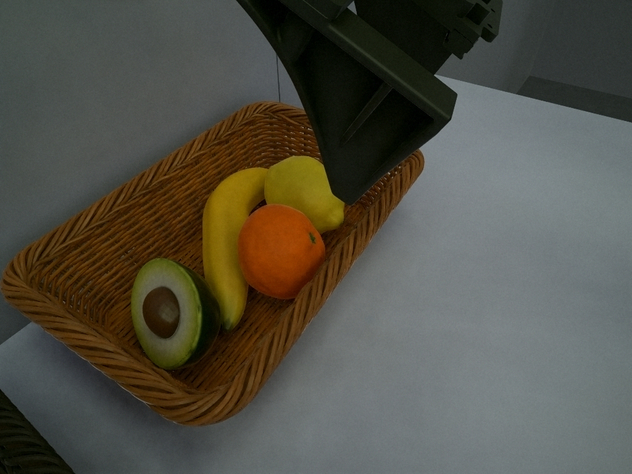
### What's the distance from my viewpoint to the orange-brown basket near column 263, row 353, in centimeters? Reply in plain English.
Seen from the camera, the orange-brown basket near column 263, row 353 lies at a depth of 22.8 cm.

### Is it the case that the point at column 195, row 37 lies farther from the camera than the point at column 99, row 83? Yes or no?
yes

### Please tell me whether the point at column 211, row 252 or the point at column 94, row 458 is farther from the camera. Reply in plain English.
From the camera's viewpoint, the farther of the point at column 211, row 252 and the point at column 94, row 458 is the point at column 211, row 252.

